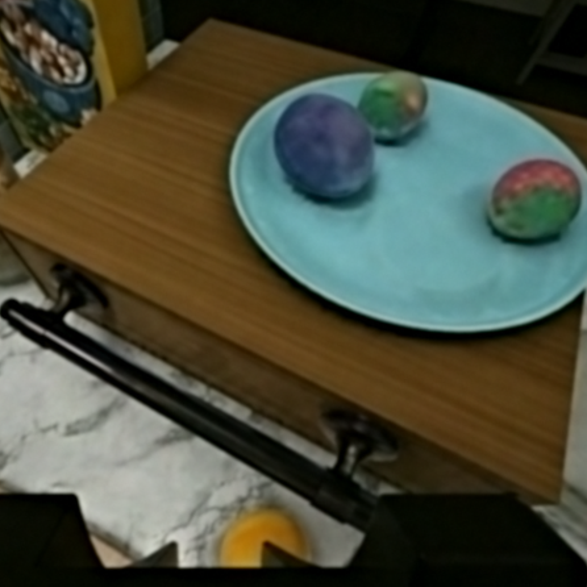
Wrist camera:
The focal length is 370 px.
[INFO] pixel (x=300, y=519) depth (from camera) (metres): 0.278
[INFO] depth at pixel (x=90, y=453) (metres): 0.270
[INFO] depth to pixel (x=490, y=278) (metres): 0.274
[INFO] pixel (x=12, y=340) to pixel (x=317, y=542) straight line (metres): 0.323
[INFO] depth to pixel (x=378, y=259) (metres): 0.269
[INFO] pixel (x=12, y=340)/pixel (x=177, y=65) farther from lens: pixel (x=177, y=65)
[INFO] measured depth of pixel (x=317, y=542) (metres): 0.272
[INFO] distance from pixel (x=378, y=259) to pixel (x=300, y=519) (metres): 0.201
